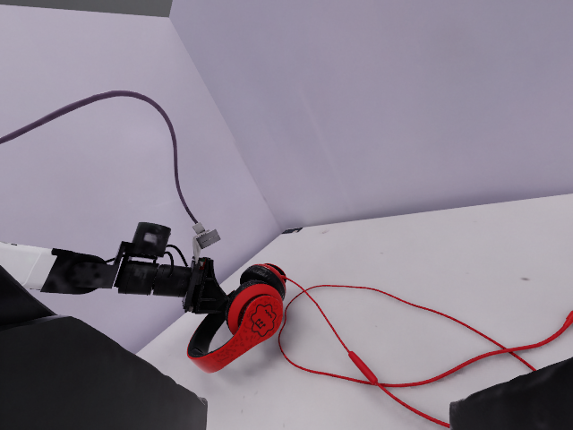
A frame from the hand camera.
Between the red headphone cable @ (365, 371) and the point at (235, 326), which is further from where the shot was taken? The point at (235, 326) is further away.
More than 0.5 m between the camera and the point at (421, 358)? no
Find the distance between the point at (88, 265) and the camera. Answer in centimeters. It's about 31.3 cm away.
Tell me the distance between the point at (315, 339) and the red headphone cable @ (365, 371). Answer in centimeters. Estimated: 11.6 cm.
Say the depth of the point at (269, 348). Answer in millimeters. 359 mm from the camera.
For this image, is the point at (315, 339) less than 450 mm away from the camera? yes
